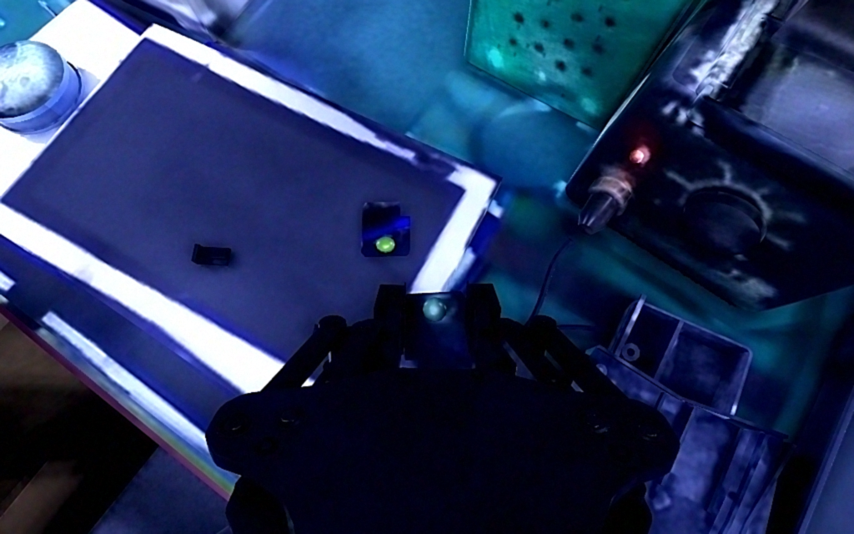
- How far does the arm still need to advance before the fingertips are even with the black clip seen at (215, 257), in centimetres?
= 7
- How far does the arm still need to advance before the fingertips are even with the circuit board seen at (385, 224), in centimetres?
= 8
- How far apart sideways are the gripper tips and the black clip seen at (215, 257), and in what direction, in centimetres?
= 11 left
